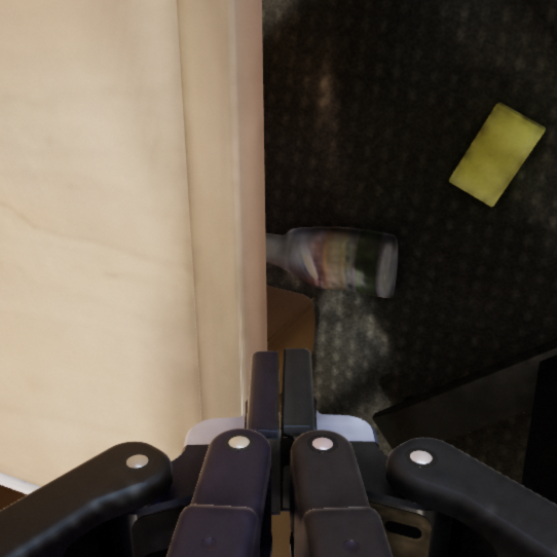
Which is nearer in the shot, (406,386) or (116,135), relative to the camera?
(116,135)

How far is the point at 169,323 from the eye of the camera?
0.244 metres

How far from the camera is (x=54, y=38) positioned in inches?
8.76

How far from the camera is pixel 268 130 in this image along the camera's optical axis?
961 millimetres

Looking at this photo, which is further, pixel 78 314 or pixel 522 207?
pixel 522 207

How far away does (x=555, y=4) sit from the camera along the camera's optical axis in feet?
2.489

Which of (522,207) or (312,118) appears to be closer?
(522,207)

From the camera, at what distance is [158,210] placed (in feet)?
0.748

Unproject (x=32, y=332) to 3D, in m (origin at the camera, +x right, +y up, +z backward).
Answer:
(-0.107, -0.023, -0.278)

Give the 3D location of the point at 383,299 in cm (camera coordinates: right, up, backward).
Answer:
(16.0, -3.2, -97.3)

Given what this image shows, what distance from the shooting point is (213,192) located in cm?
21.3

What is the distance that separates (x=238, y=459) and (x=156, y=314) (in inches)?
5.39

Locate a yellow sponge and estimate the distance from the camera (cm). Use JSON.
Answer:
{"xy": [511, 150], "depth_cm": 80.9}

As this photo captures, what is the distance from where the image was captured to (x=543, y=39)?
77.5cm

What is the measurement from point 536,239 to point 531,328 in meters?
0.128

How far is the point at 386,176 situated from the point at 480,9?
0.239 m

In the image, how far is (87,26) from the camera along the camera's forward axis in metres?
0.215

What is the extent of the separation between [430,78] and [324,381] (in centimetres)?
50.3
